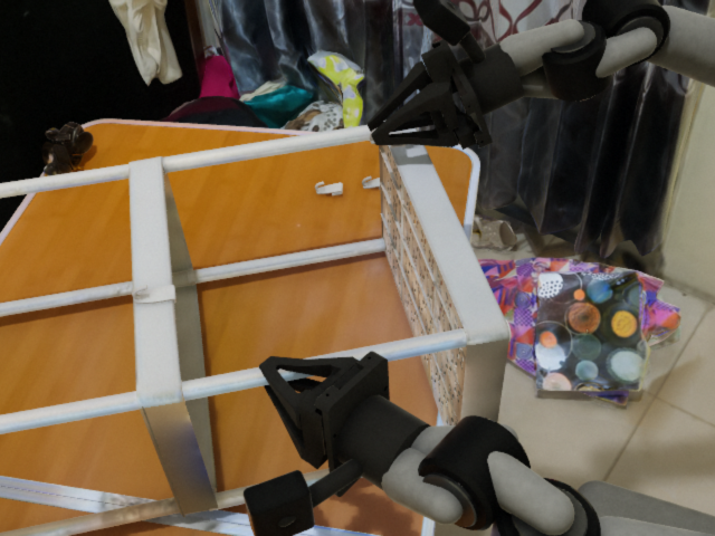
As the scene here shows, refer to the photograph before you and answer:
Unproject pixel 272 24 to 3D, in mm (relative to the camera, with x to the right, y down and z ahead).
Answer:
(-221, -632, 2125)

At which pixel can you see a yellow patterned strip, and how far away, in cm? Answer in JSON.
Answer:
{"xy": [336, 68], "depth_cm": 209.9}

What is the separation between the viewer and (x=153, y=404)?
0.63m

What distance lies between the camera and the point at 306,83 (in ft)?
7.45

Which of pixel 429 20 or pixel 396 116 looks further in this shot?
pixel 396 116

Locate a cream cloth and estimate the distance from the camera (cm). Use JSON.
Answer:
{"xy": [150, 56], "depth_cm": 205.0}

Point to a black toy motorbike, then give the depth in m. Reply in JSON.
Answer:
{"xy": [55, 156], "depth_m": 1.109}

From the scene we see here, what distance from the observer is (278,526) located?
1.800ft

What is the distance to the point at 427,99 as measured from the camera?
0.75m

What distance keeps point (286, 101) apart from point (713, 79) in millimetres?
1584

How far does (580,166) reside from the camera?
1850mm

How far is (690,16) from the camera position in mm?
762

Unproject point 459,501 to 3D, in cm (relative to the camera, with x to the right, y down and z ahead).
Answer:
(6.3, 14.5, 51.1)

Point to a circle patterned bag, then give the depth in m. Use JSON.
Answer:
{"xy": [609, 317], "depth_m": 1.767}

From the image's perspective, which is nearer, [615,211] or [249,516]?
[249,516]

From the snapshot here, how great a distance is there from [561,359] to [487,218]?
0.44 m

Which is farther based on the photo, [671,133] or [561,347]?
[561,347]

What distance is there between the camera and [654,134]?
65.55 inches

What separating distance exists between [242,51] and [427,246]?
5.411ft

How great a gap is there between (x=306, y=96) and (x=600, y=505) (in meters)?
1.37

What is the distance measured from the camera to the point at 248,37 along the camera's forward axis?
222.5 centimetres
